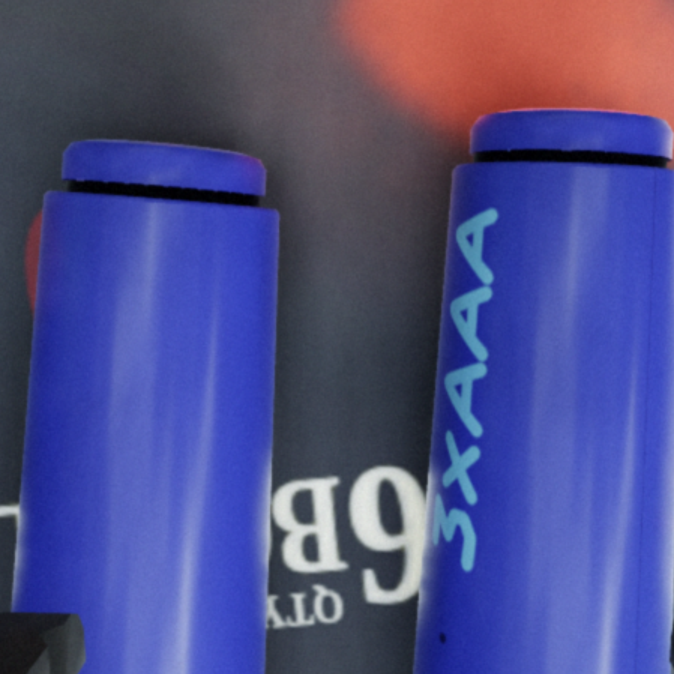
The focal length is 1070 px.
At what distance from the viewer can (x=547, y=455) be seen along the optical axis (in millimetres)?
135

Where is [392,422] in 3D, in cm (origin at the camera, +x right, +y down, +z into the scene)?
(0.9, 1.4, 17.2)

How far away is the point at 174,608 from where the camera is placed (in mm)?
140

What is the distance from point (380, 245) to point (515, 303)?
38 millimetres

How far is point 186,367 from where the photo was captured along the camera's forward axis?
0.14 m

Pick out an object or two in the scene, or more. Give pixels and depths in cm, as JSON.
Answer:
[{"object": "blue casing", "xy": [577, 222], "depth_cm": 13.3}]

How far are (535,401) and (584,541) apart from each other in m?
0.02

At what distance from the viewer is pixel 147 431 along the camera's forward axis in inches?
5.41

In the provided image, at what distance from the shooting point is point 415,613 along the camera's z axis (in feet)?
0.58

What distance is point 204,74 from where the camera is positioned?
0.17 m

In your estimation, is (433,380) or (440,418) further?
(433,380)

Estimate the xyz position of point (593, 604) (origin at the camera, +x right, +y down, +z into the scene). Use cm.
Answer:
(3.3, 3.4, 13.6)

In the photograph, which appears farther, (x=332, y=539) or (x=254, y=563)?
(x=332, y=539)

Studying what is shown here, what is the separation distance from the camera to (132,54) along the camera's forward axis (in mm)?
167

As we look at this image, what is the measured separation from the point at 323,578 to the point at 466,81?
0.08m

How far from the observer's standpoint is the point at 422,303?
0.17 m

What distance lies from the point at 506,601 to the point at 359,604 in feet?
0.14

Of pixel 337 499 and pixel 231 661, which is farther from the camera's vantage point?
pixel 337 499
